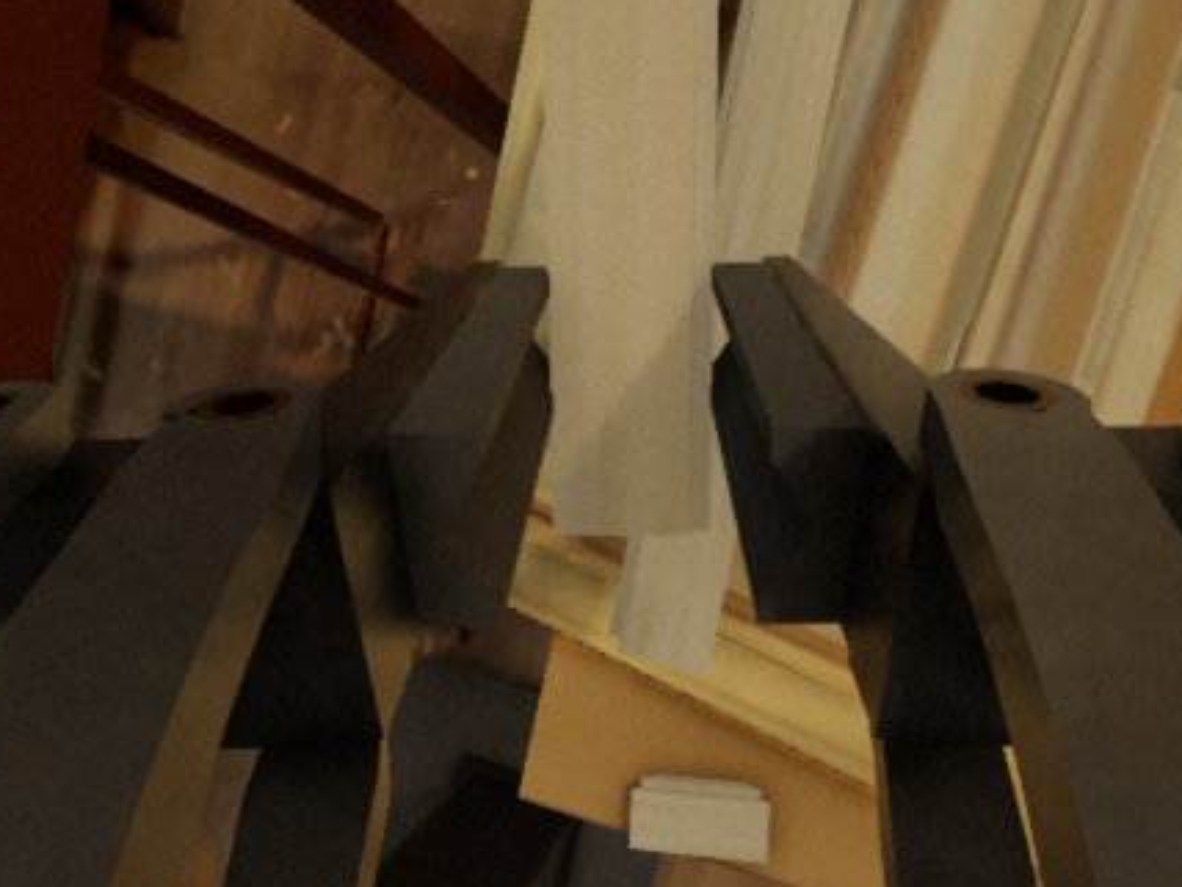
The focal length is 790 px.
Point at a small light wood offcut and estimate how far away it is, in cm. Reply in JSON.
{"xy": [719, 813], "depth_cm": 27.4}
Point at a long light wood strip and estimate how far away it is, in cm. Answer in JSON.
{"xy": [597, 109], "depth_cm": 10.8}
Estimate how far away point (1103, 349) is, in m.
0.199
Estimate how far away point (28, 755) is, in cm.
2.5
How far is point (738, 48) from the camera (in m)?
0.180
